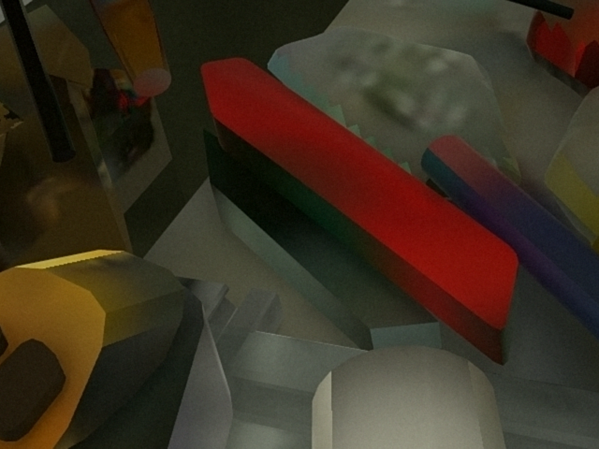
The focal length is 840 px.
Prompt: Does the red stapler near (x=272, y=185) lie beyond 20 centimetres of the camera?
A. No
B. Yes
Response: B.

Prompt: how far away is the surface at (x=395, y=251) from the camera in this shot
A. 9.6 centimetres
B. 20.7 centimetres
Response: B.

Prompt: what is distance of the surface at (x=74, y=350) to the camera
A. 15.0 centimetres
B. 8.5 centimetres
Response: A.

